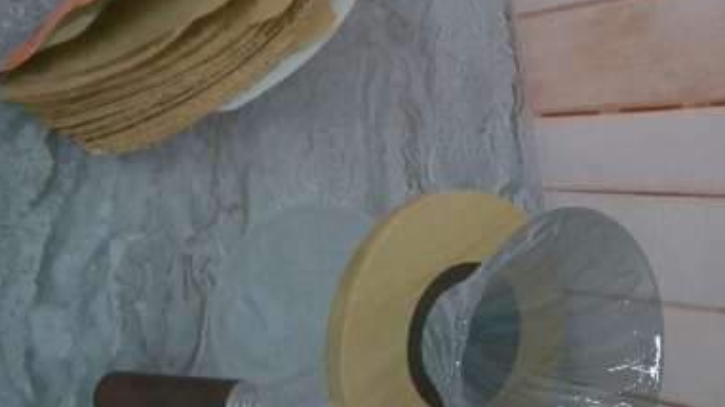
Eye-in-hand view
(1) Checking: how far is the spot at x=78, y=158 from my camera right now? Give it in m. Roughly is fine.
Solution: 0.35m
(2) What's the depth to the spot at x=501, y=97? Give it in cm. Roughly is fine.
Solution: 49cm
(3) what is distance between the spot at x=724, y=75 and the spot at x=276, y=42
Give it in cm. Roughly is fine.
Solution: 25cm
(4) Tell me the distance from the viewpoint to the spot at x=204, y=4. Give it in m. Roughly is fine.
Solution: 0.29m
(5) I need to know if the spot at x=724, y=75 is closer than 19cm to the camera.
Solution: Nope
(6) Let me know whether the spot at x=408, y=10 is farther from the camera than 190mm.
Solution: Yep
